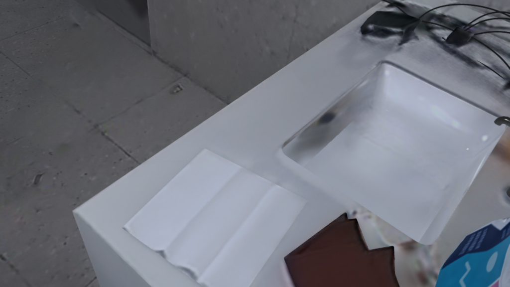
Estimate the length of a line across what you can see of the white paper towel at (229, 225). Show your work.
True size ~ 21.3 cm
Opposite edges: (167, 183), (271, 254)
Size in the image = sqrt((271 - 167)**2 + (254 - 183)**2) = 126 px
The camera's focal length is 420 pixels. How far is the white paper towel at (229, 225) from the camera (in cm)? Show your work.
Depth = focal length * true size / size in the image = 420 * 21.3 / 126 = 71.0 cm
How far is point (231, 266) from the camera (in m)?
0.62
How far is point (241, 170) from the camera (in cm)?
75.3
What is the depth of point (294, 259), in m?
0.63
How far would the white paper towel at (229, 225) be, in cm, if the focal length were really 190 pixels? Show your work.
Depth = focal length * true size / size in the image = 190 * 21.3 / 126 = 32.1 cm
